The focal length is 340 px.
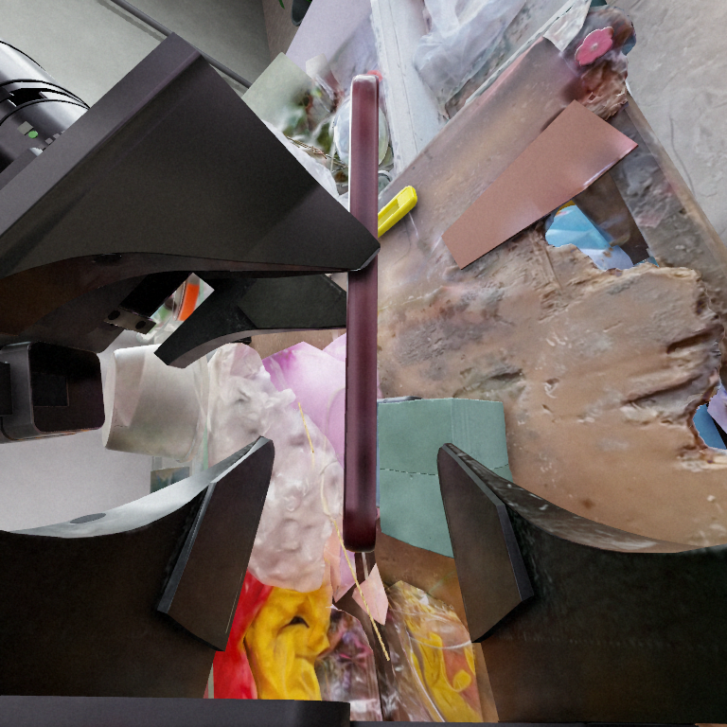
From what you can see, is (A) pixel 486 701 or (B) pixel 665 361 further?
(A) pixel 486 701

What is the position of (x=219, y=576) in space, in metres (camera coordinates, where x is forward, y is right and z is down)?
(0.093, -0.040, 0.059)

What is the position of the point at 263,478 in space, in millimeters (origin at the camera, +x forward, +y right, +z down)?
(131, -39, 44)

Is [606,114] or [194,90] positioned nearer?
[194,90]

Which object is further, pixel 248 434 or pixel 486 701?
pixel 248 434

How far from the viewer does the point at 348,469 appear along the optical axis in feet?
0.360

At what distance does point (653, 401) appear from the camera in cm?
22.4

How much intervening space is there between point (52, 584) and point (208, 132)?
111 millimetres

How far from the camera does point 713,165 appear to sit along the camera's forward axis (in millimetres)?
728

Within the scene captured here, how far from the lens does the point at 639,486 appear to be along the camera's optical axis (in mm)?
222

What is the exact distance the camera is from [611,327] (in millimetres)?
241

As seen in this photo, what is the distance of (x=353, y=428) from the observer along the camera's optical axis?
0.111 metres

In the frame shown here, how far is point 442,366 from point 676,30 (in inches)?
42.84

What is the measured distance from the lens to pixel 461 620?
12.09 inches

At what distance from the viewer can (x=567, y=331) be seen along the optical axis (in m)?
0.262

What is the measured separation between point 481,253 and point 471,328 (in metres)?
0.071

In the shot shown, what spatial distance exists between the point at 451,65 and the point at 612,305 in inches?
34.84
